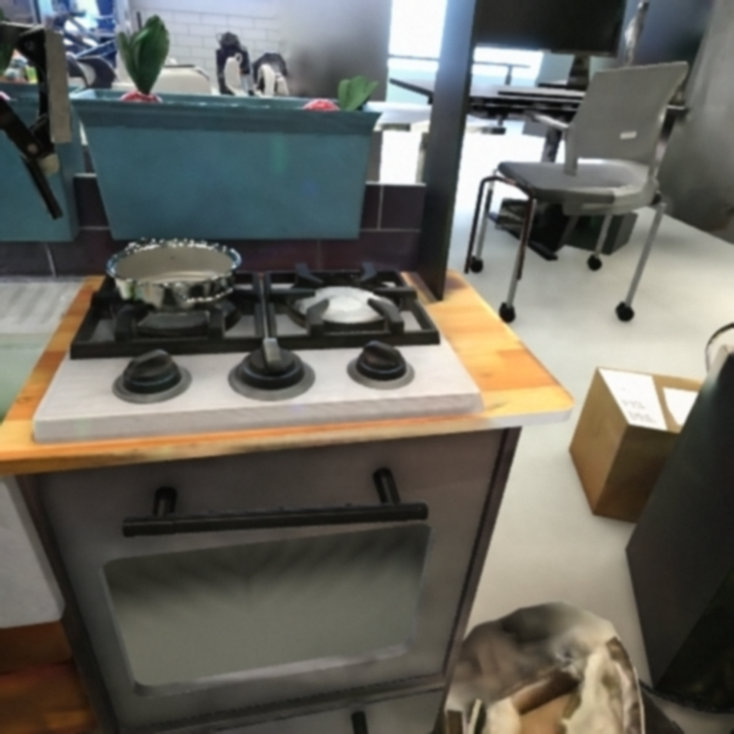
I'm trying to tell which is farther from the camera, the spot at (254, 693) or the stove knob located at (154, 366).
The spot at (254, 693)
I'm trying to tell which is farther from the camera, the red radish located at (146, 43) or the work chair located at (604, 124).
The work chair
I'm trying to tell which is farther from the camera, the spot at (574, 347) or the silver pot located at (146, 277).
The spot at (574, 347)
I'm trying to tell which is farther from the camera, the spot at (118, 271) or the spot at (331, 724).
The spot at (331, 724)
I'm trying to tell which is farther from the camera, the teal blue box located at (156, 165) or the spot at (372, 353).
The teal blue box located at (156, 165)
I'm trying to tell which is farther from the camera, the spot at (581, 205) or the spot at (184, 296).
The spot at (581, 205)
